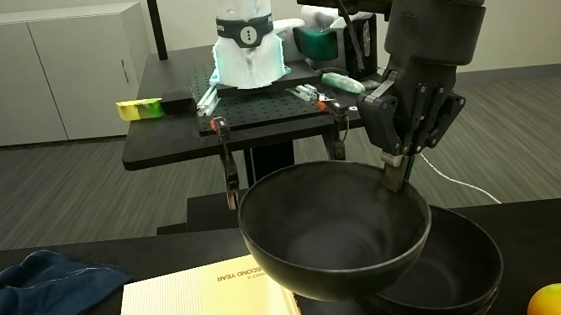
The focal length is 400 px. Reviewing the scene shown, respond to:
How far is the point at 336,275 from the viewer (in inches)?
11.30

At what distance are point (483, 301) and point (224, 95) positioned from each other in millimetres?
629

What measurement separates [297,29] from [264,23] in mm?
127

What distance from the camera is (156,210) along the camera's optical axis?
192.8cm

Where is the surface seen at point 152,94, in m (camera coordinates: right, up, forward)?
(-0.324, 0.160, 1.014)

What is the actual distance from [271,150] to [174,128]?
216 millimetres

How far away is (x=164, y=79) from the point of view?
1112 millimetres

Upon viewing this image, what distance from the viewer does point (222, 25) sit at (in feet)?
2.681

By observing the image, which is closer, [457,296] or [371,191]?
[371,191]

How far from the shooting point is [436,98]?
36.0 cm

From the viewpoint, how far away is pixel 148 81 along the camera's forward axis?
1.111 m

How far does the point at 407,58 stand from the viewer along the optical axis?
328 mm

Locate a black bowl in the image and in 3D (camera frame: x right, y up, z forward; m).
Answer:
(335,244), at (0.053, -0.086, 0.398)

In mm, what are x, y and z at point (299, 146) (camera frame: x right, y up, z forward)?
(109, 65, 2396)

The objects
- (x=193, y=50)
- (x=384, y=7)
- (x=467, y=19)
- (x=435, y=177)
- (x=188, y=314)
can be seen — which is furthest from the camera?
(x=435, y=177)

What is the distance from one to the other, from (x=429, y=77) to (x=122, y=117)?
72.1 cm

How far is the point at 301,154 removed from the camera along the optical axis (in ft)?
7.560

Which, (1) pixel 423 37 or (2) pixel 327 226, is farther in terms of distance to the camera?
(2) pixel 327 226
